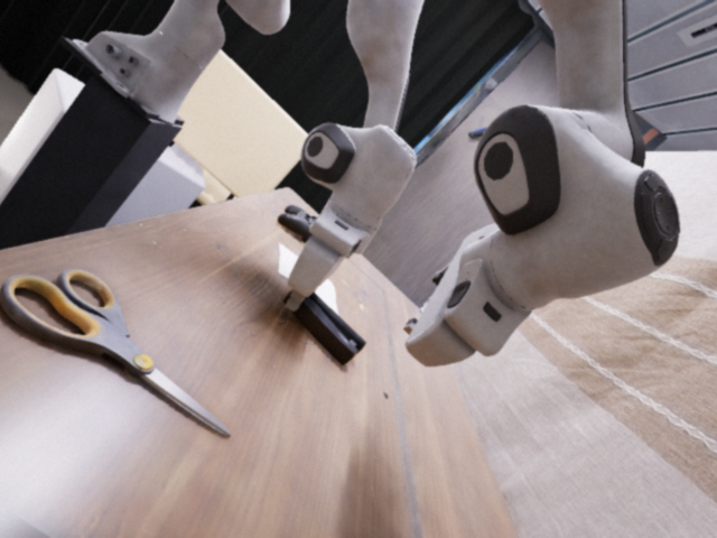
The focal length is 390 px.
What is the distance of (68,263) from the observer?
0.36 m

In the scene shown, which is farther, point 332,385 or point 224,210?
point 224,210

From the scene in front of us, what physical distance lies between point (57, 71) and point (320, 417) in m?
1.58

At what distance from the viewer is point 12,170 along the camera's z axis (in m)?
1.28

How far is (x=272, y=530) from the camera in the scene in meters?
0.30

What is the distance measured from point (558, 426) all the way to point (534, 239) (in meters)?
0.55

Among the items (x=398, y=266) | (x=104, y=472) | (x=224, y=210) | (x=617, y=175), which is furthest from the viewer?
(x=398, y=266)

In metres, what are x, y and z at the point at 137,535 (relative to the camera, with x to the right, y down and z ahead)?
(-0.131, 0.159, 0.236)

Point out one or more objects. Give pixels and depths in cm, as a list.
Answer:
- scissors [99,336]: 30.7 cm
- black stapler [327,334]: 60.5 cm

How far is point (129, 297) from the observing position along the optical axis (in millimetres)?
382

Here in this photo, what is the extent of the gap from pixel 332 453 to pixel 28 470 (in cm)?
27.4

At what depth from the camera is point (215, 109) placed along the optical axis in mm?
1732

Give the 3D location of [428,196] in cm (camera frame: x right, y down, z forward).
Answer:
(45.3, -46.4, 248.2)

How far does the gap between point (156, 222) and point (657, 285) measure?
0.88 m

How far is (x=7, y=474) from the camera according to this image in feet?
0.70

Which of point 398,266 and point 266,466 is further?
point 398,266

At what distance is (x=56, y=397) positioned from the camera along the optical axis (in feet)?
0.86

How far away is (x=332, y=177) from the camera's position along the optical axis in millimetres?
567
